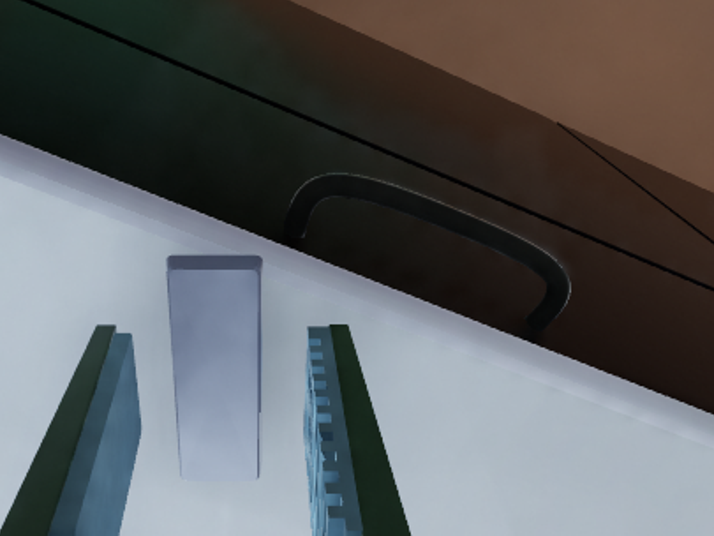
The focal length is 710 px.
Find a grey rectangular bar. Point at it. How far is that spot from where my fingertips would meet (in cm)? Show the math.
Where the fingertips would meet: at (223, 382), depth ≈ 13.2 cm
Grey rectangular bar: at (212, 348), depth ≈ 12.9 cm
Forward = object depth − fingertip depth = 12.9 − 13.2 = -0.3 cm
Right of the fingertips ≈ -0.2 cm
Down from the fingertips ≈ -0.7 cm
Distance = √(forward² + right² + down²) = √((-0.3)² + (-0.2)² + (-0.7)²) = 0.8 cm
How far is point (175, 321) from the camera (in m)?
0.13
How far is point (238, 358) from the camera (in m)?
0.13
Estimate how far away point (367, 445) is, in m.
0.10
